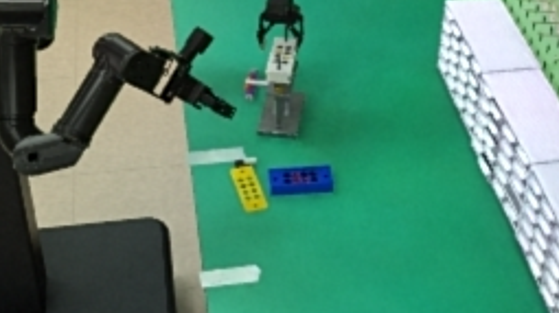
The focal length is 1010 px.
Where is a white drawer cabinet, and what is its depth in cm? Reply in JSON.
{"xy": [507, 123], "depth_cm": 229.4}
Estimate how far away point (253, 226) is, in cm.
229.2
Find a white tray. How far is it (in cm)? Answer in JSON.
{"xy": [286, 75], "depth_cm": 244.2}
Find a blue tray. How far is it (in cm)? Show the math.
Pixel: (277, 184)
Edges: (269, 182), (332, 178)
Apparent span = sqrt((332 - 269)^2 + (182 - 178)^2) = 63 px
True span ≈ 14.9 cm
Distance = focal length * true span / apparent span = 1010 * 14.9 / 63 = 238.9 cm
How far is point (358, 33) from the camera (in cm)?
293.9
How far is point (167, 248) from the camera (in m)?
3.02
